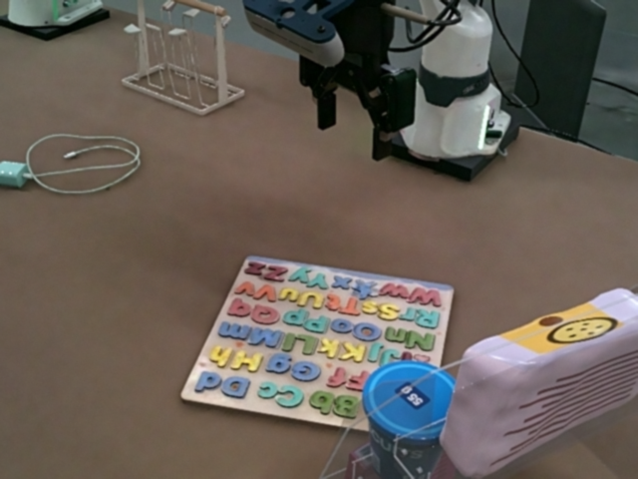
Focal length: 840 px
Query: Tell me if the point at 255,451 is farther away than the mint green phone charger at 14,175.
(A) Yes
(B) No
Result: B
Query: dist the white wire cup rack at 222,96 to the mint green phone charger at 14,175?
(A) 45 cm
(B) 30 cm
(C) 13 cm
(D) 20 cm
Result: A
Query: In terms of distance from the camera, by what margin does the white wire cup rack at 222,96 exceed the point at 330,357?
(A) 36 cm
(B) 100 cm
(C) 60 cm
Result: C
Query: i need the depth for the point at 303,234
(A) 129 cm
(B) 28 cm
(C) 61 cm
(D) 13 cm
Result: A
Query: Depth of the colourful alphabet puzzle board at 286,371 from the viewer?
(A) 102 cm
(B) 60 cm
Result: A
